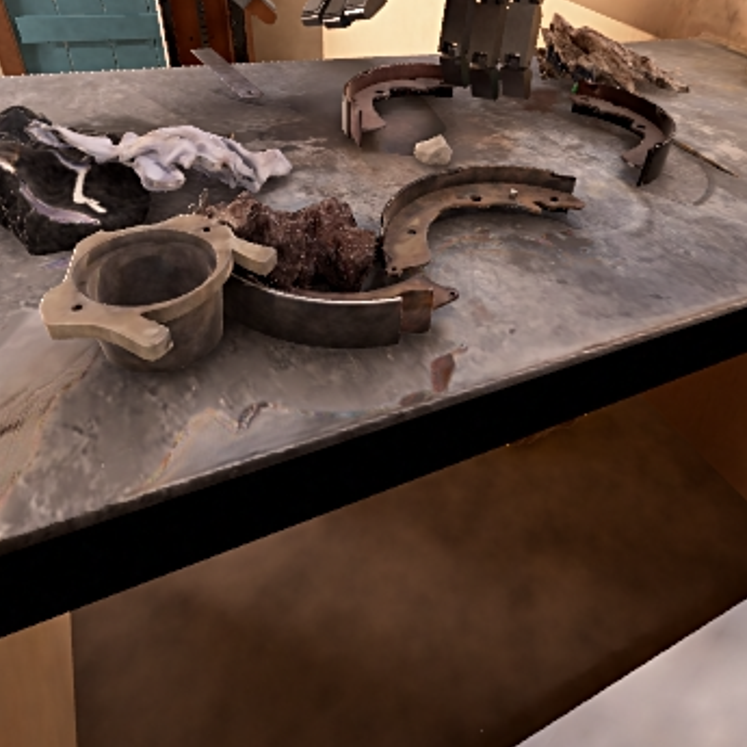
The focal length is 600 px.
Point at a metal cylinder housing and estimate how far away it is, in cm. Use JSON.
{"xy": [178, 291], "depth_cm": 38.7}
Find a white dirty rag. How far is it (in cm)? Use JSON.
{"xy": [217, 154], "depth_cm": 46.7}
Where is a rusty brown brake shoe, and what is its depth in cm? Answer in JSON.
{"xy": [367, 89], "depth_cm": 68.5}
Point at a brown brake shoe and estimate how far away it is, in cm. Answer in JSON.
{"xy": [603, 105], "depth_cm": 71.6}
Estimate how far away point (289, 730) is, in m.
0.885
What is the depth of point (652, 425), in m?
1.426
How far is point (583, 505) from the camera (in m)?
1.235
